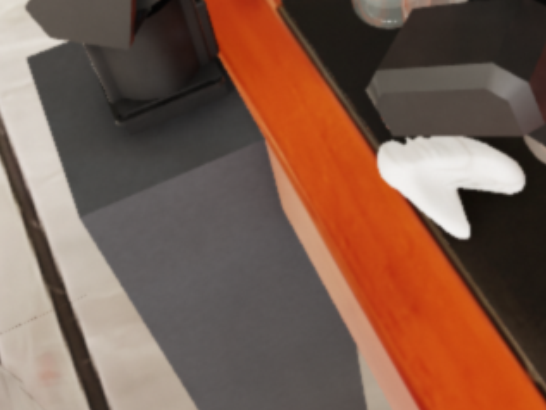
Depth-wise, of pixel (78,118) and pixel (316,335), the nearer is pixel (78,118).
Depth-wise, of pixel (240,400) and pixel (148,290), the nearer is pixel (148,290).
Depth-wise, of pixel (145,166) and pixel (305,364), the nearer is pixel (145,166).
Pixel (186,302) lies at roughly 53.2 cm from the camera.
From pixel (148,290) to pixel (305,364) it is 21.1 cm.
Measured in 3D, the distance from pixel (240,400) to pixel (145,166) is 29.4 cm.
